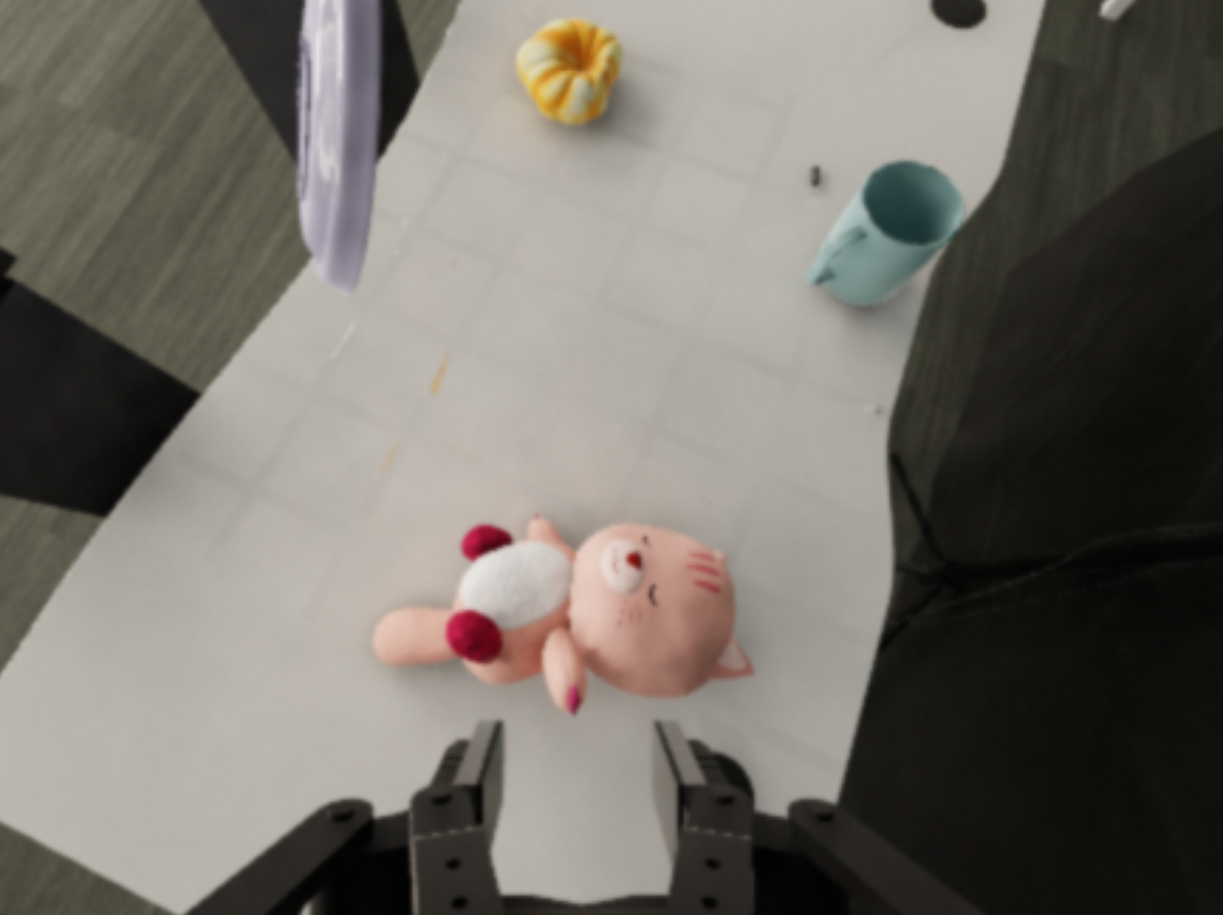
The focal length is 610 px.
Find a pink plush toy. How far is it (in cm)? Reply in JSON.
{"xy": [509, 631], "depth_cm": 38.5}
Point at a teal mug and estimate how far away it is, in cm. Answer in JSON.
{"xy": [865, 255], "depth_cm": 47.7}
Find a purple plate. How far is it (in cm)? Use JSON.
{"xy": [326, 131], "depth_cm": 29.5}
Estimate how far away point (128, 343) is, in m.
1.28
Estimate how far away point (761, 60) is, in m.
0.62
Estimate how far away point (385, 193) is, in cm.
57.2
